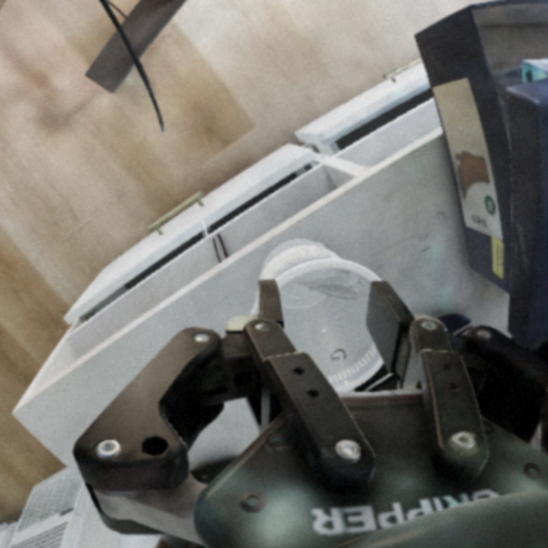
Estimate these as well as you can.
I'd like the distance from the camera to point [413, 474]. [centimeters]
Approximately 7.4 cm

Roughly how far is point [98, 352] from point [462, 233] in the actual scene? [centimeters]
Approximately 44.4 cm

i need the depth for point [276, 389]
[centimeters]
Approximately 9.5 cm

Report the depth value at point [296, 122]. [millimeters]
Approximately 970 mm

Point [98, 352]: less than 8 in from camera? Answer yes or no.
No

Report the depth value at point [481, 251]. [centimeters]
Approximately 40.7 cm

